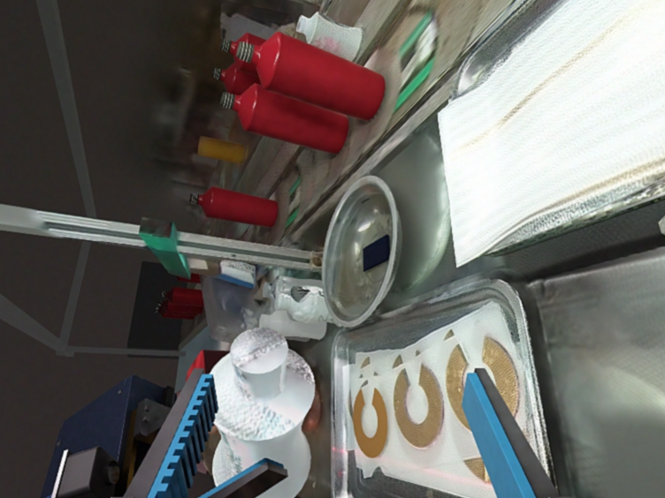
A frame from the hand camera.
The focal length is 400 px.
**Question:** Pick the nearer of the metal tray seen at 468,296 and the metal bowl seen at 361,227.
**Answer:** metal tray

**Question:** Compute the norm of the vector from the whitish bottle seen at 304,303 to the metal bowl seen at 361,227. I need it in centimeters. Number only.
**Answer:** 14.3

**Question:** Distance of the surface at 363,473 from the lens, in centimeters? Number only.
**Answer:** 50.7

